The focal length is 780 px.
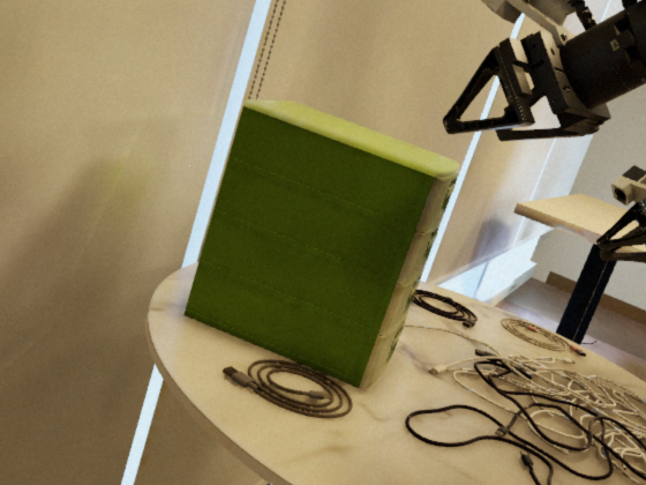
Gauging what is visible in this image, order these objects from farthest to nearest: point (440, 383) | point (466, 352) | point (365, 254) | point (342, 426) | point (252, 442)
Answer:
point (466, 352) > point (440, 383) > point (365, 254) > point (342, 426) > point (252, 442)

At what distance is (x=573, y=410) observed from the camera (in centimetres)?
98.7

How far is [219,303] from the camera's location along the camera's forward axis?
879 mm

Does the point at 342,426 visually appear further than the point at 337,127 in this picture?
No

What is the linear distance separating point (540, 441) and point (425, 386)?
14.6 centimetres

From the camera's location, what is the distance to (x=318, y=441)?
28.04 inches

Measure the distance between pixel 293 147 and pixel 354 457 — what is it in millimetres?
325

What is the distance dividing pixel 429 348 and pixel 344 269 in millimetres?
269

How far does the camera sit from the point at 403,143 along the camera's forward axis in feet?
3.01

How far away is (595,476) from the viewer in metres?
0.81

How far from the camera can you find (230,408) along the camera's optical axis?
0.72m

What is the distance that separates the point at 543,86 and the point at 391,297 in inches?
12.27

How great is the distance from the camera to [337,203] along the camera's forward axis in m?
0.82

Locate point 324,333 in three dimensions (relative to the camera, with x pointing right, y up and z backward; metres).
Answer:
(0.002, -0.099, -0.851)

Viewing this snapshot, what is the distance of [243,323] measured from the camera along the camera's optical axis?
34.47 inches

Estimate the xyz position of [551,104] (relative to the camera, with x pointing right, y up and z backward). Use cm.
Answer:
(17.0, 10.3, -57.7)
